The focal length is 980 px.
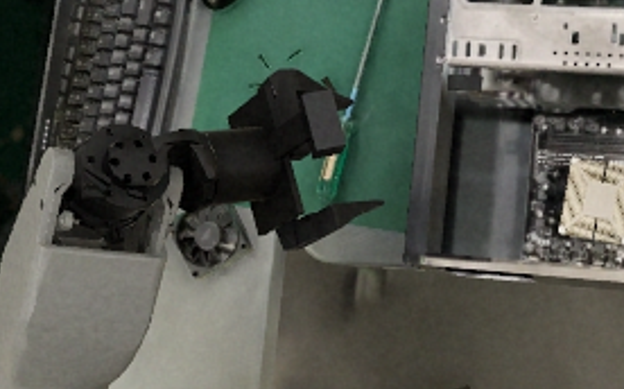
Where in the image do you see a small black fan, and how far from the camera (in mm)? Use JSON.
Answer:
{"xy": [211, 238], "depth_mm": 1094}

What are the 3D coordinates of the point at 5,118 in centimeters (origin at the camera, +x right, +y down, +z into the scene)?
(-30.0, -7.4, 103.5)

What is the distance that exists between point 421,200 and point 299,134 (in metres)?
0.195

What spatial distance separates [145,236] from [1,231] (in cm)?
32.9

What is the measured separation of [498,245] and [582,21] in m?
0.267

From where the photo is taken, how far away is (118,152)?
26.94 inches

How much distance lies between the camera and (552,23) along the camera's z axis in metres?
0.858

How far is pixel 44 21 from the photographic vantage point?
1075mm

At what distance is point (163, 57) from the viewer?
1.140 metres

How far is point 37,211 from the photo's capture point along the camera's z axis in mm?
701

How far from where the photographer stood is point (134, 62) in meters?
1.147

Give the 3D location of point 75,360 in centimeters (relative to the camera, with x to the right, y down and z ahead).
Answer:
(-16.8, 12.1, 73.7)

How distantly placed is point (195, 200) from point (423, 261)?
0.224 m

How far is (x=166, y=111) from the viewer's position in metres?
1.135

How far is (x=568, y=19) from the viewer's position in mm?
854
